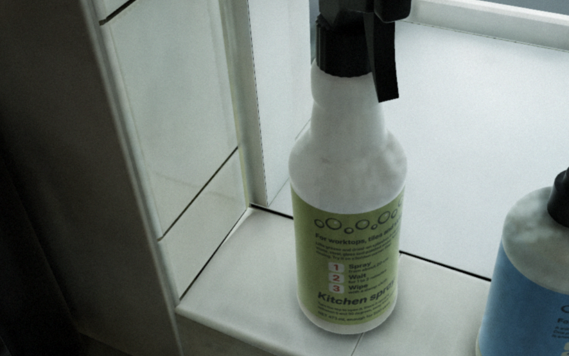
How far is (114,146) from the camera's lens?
0.37m

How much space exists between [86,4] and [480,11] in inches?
18.69

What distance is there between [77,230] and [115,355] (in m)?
0.14

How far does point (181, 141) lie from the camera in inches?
16.48

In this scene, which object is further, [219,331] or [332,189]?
[219,331]

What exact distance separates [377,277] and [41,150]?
0.21 m

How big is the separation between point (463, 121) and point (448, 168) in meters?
0.06

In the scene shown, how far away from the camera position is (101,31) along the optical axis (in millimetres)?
329

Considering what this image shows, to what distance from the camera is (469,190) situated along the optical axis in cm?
53.3

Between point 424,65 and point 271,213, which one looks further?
point 424,65

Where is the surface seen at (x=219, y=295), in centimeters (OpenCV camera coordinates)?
(-4.5, 8.2, 47.6)

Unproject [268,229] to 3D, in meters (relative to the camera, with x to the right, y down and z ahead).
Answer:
(-0.012, 0.039, 0.518)

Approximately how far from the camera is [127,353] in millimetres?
547

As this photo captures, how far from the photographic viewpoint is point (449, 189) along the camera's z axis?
1.753 feet

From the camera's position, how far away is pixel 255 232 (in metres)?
0.52

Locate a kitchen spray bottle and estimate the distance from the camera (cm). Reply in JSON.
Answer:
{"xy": [336, 244], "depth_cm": 38.1}

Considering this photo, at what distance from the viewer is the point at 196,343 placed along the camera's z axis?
1.592ft

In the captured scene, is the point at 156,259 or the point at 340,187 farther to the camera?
the point at 156,259
